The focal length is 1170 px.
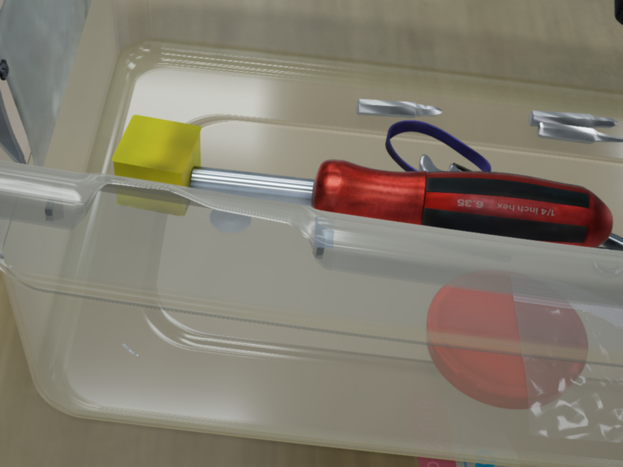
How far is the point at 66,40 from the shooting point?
413 mm

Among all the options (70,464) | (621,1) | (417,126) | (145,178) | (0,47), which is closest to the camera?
(0,47)

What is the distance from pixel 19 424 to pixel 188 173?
0.121 m

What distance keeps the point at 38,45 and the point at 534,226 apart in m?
0.192

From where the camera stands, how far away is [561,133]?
20.49 inches

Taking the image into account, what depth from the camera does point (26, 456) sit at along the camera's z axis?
386mm

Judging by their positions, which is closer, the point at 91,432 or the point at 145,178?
the point at 91,432

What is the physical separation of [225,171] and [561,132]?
15.8 centimetres

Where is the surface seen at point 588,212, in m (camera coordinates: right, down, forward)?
(0.105, -0.008, 0.441)

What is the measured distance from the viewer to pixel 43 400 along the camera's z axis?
40.2 centimetres

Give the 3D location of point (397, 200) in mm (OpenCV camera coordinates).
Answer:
(33, -13, 447)

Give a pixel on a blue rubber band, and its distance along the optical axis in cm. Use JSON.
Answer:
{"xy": [485, 166], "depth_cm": 49.6}

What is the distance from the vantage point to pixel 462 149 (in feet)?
1.655

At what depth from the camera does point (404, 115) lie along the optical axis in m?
0.520

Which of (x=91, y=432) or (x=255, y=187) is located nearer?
(x=91, y=432)

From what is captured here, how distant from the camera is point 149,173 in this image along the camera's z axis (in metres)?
0.450

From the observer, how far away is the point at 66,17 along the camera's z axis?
413 mm

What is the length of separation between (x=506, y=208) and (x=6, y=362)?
0.627 feet
